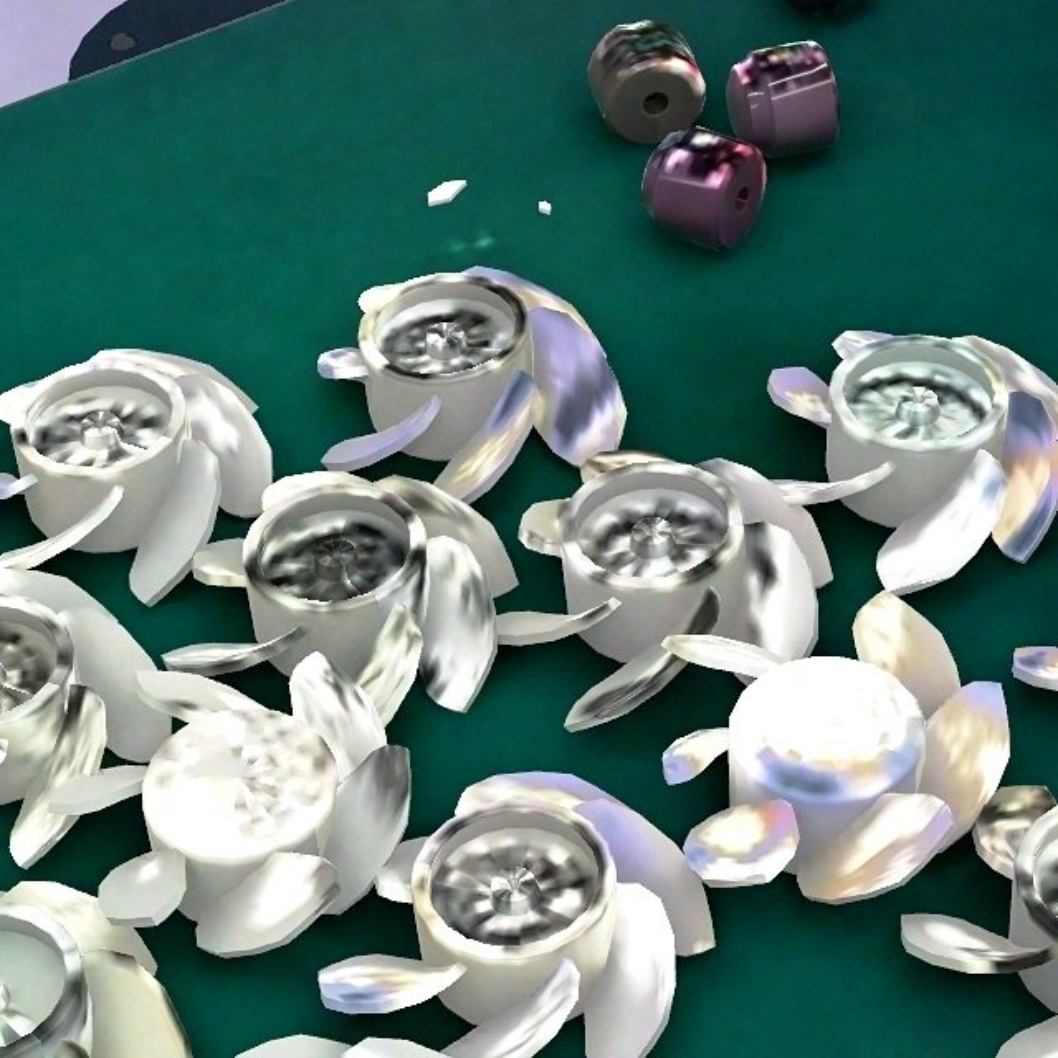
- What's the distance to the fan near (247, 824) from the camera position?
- 45 centimetres
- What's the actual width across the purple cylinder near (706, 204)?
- 2 centimetres
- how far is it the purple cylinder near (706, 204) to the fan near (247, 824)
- 15 centimetres
